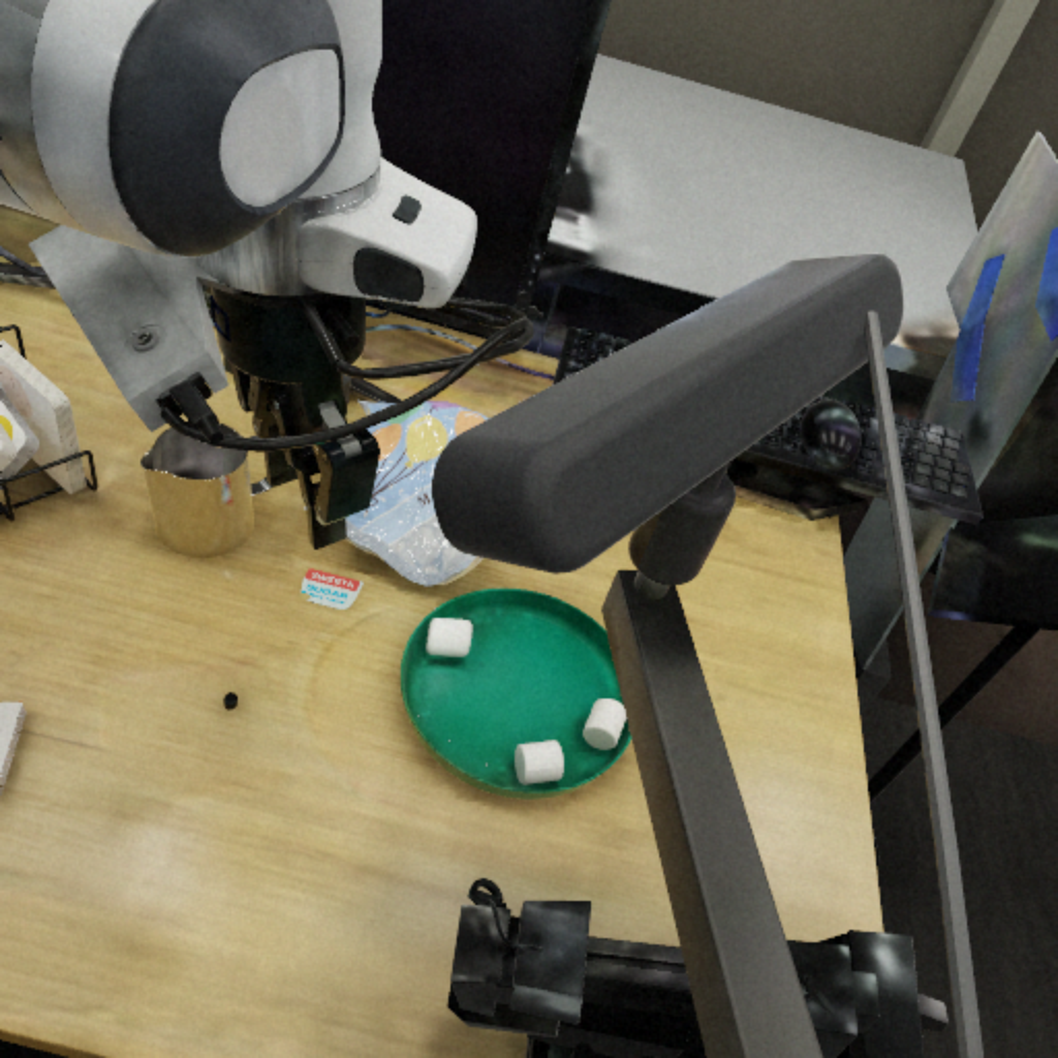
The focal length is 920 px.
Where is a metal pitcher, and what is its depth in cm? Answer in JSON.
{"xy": [184, 496], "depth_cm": 70.1}
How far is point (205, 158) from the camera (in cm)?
28.2
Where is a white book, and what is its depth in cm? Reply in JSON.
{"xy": [19, 437], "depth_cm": 69.2}
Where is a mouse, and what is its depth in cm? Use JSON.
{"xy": [837, 430], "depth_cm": 88.6}
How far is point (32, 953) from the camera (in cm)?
52.6
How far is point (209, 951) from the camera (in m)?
0.55
